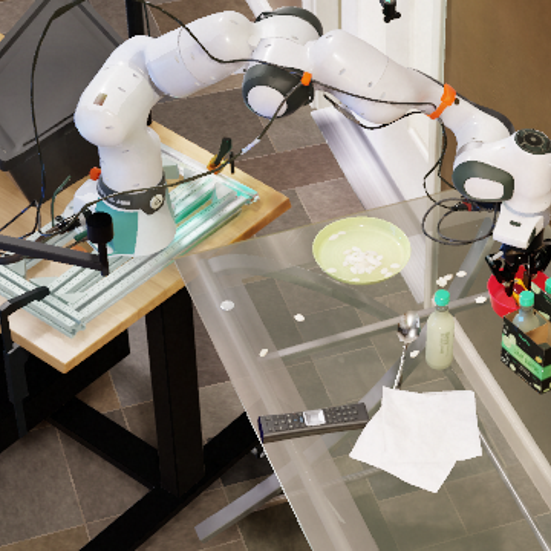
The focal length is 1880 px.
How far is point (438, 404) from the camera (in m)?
3.297
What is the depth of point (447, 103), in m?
3.293
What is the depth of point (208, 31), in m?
3.167
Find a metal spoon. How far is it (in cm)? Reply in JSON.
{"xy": [407, 326], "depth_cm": 343.5}
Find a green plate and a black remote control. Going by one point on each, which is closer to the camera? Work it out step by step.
Green plate: pixel (329, 256), depth ~ 357.2 cm
Black remote control: pixel (351, 412), depth ~ 324.4 cm
Comparison: 324.4 < 357.2
Closer to the camera: black remote control
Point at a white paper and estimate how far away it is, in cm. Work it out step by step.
Location: (447, 430)
Edges: (379, 410), (480, 455)
Size in pixels = sqrt((480 - 379)**2 + (455 - 410)**2) = 111 px
Real size ~ 19.2 cm
Distance = focal length * real size / size in pixels = 1880 * 19.2 / 111 = 325.2 cm
